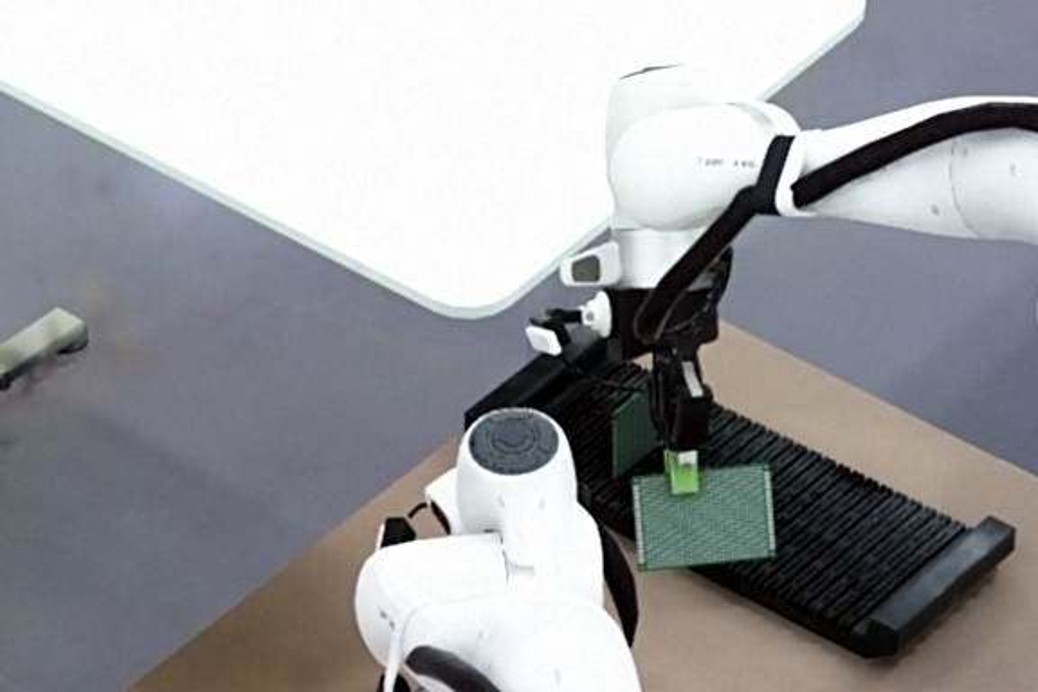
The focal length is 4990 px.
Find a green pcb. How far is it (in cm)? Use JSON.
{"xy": [739, 507], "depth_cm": 418.6}
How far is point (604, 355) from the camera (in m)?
4.558
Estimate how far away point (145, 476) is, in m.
5.944
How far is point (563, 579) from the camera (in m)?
3.663
